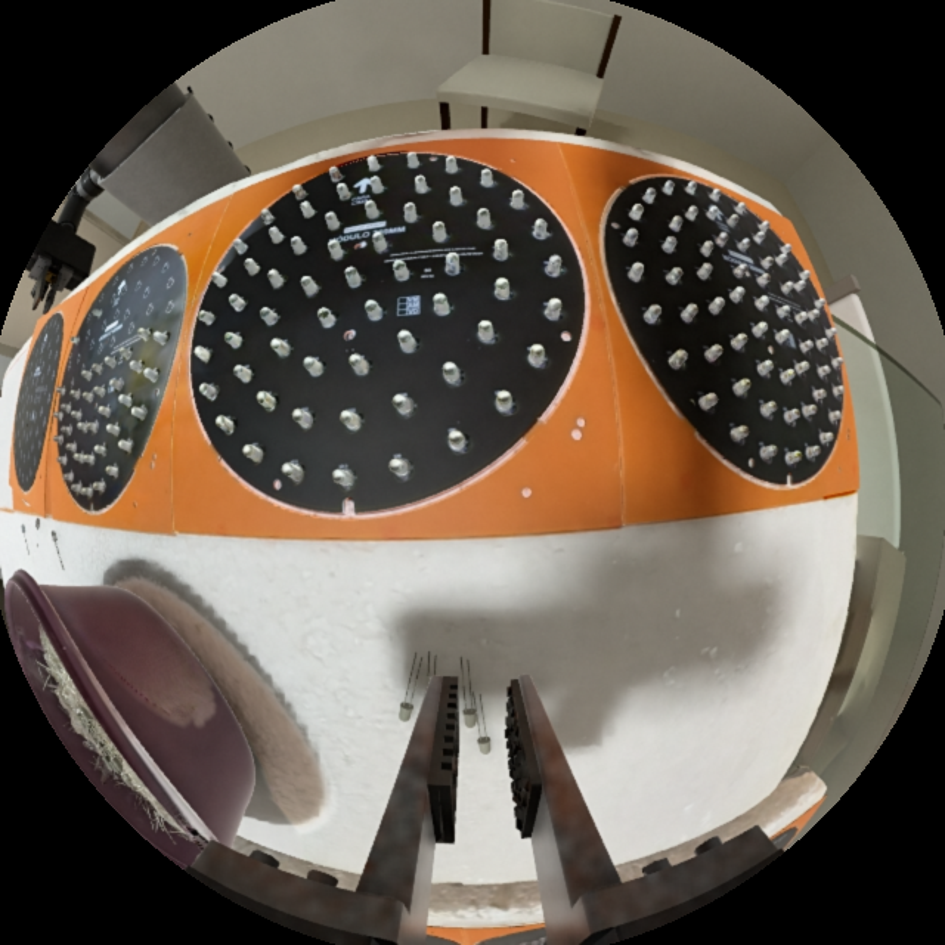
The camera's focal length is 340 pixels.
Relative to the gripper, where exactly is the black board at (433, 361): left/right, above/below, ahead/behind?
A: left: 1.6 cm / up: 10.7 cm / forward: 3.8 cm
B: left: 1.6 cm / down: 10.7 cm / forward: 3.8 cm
A
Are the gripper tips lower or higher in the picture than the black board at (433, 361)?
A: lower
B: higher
A
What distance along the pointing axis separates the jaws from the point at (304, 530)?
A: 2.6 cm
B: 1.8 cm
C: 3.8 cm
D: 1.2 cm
C
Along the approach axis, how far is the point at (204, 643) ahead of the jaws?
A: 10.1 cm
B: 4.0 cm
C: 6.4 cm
B
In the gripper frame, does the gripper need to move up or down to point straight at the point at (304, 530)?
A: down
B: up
B
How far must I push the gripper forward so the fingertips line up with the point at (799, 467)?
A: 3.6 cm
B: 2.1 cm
A
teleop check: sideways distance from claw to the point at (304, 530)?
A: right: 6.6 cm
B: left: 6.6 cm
B
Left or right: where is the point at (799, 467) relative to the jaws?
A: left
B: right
B
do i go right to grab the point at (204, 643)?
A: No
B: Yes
A
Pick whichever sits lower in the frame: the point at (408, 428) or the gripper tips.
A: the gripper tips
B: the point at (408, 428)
A
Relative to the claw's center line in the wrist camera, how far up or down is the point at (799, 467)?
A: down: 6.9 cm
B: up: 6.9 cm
B
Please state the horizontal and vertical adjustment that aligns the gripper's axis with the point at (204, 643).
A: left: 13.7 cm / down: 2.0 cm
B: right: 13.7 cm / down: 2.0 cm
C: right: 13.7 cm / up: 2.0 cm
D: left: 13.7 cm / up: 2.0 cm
A
